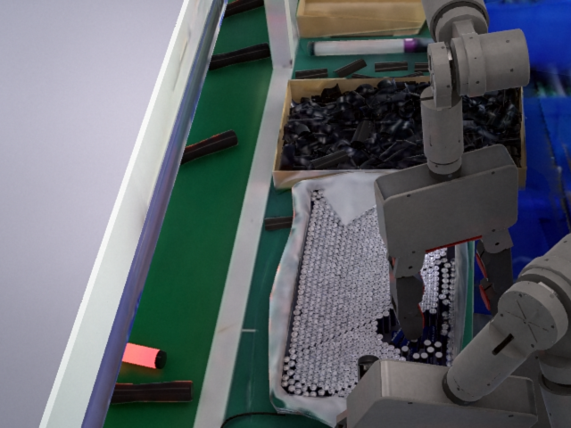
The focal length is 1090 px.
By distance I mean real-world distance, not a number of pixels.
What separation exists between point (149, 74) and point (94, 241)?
0.834 ft

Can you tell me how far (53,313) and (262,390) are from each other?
0.645m

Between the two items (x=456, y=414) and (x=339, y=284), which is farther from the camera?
(x=339, y=284)

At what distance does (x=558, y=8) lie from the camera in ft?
7.164

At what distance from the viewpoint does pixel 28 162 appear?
3.724ft

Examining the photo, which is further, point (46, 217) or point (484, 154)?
point (484, 154)

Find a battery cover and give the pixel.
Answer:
[391, 64]

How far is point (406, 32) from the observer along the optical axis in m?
2.144

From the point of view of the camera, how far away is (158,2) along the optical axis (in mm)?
1317

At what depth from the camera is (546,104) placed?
2100 millimetres

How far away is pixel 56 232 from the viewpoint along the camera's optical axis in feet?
3.475

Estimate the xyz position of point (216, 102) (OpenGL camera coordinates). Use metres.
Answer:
(-0.131, 0.212, -2.056)

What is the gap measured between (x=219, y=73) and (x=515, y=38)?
0.976 meters

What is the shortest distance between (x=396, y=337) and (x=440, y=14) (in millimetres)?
511

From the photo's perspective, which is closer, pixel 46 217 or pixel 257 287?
pixel 46 217

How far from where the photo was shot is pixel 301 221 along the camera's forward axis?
174.5 cm

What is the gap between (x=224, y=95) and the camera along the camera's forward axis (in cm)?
206.7

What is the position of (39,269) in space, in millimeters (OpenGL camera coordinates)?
(-233, -53, -1026)
